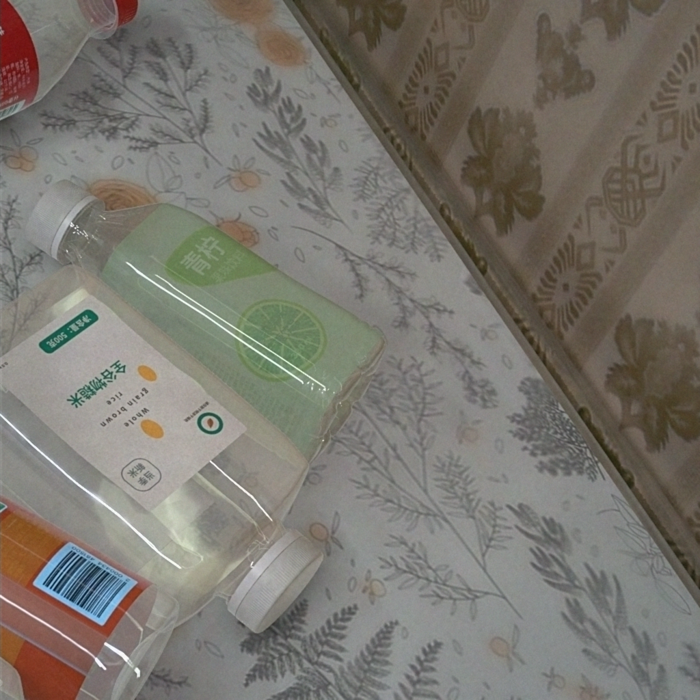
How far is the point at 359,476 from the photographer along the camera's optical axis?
27.26 inches

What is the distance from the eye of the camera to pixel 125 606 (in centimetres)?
55.0

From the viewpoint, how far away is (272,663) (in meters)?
0.624

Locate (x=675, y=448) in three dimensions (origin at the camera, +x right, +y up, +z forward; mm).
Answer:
(153, -46, 751)

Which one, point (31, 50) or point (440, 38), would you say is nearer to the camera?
point (31, 50)

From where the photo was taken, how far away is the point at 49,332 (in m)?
0.623

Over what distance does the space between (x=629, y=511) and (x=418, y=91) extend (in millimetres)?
268

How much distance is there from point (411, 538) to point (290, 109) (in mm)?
257

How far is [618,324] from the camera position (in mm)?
766

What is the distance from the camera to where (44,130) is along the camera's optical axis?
2.503ft

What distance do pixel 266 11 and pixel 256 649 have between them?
0.386 meters

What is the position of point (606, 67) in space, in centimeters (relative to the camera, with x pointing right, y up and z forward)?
(11.8, 13.0, 73.6)

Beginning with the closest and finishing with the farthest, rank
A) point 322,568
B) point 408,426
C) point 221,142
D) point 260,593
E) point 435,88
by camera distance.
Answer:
1. point 260,593
2. point 322,568
3. point 408,426
4. point 221,142
5. point 435,88

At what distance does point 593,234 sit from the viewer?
0.767 m

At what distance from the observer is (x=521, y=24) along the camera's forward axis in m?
0.778

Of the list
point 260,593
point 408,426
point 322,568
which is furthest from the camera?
point 408,426

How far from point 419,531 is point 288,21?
32.1cm

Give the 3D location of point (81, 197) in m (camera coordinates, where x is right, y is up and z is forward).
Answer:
(-0.115, 0.066, 0.685)

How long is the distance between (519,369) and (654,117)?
0.134 m

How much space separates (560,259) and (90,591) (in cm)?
33.5

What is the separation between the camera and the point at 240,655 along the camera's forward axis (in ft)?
2.039

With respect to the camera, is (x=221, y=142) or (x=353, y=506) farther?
(x=221, y=142)

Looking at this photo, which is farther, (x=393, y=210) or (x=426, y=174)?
(x=426, y=174)
